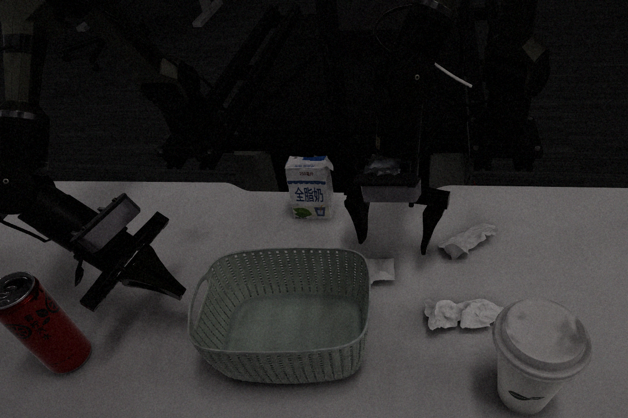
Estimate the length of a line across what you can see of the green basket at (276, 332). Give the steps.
True span: about 17.0 cm
Opposite edges: (279, 247), (279, 383)
Apparent span = 383 - 247 = 136 px
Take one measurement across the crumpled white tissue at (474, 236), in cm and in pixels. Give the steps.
True span: about 8.8 cm
Opposite edges: (445, 251), (495, 227)
Apparent span = sqrt((495 - 445)^2 + (251 - 227)^2) = 55 px
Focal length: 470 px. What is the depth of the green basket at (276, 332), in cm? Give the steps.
Distance from the camera = focal length * true span / apparent span = 470 * 17.0 / 136 = 58.8 cm
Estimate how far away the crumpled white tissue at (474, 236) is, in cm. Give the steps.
Distance from the camera = focal length * true span / apparent span = 470 * 8.8 / 55 = 75.2 cm
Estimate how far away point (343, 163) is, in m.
1.013
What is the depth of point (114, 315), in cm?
68.0
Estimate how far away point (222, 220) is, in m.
0.808
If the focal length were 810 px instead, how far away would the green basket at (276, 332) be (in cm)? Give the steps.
Distance from the camera = focal length * true span / apparent span = 810 * 17.0 / 136 = 101.2 cm
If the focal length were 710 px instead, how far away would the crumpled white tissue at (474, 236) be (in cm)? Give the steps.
Distance from the camera = focal length * true span / apparent span = 710 * 8.8 / 55 = 113.6 cm
